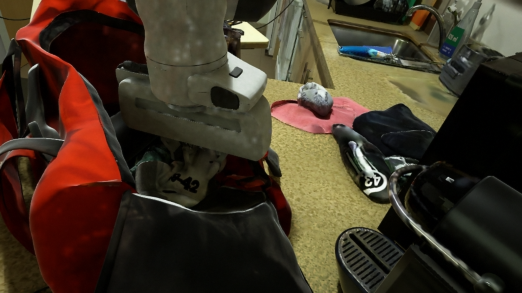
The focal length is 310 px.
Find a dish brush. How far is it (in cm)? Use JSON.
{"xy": [358, 52], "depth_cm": 115.0}
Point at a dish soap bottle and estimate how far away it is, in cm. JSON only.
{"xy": [454, 37], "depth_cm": 128.1}
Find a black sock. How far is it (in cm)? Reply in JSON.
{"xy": [372, 177], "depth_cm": 59.0}
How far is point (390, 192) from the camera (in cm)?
30.5
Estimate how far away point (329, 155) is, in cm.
66.0
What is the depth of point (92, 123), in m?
0.313
